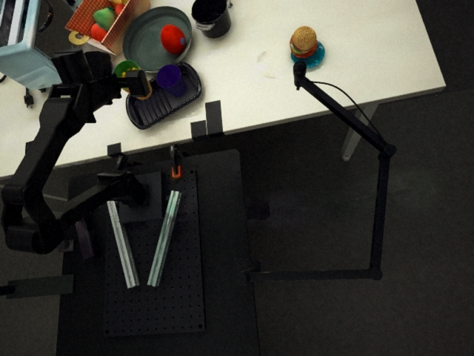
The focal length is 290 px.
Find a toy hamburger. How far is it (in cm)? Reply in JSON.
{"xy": [299, 40], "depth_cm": 79.4}
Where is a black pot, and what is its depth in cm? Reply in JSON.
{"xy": [209, 18], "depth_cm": 96.5}
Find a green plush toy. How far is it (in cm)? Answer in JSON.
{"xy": [107, 18], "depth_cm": 100.7}
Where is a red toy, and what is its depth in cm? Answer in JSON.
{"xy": [172, 45], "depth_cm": 90.0}
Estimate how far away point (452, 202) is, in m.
1.372
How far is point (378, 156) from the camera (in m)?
0.634
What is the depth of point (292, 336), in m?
1.380
